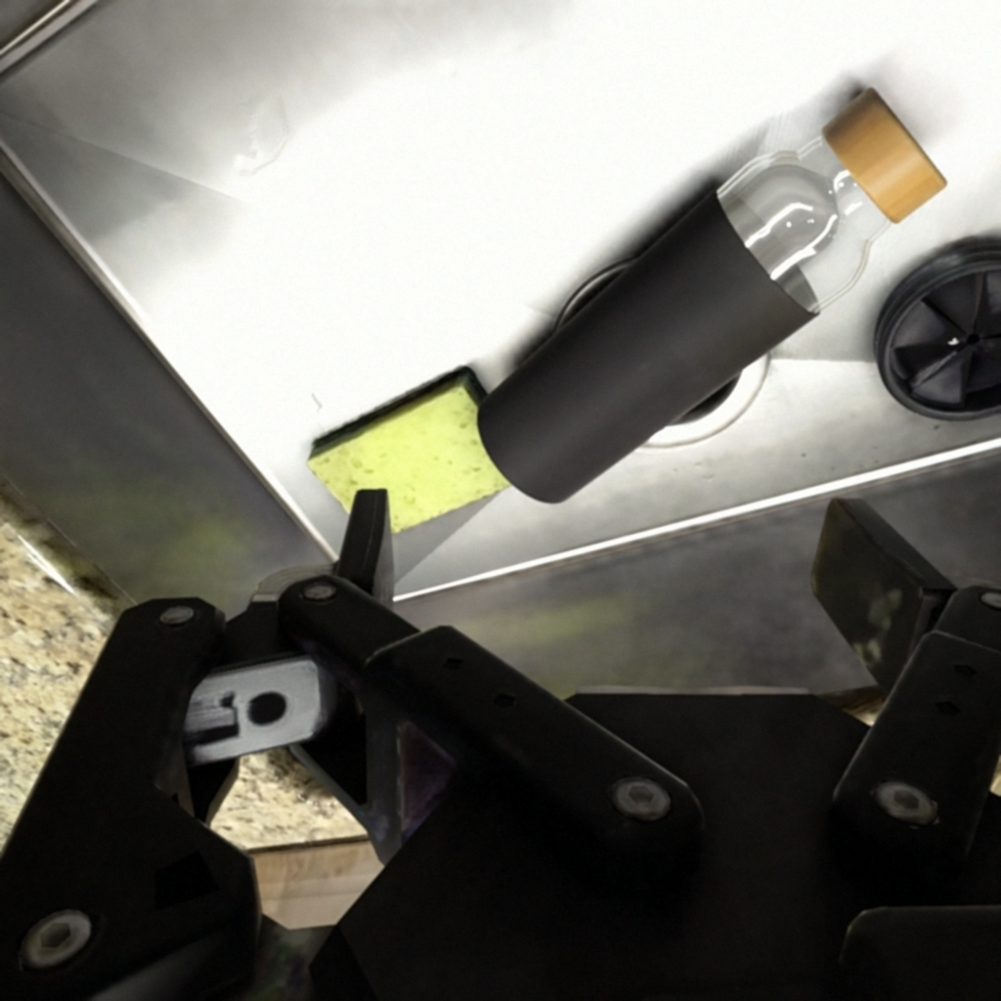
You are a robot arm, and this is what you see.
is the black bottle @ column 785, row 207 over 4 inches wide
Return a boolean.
false
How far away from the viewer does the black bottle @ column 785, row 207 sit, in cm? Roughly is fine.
I'd estimate 32 centimeters.
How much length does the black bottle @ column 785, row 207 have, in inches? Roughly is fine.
Roughly 8 inches at its longest.
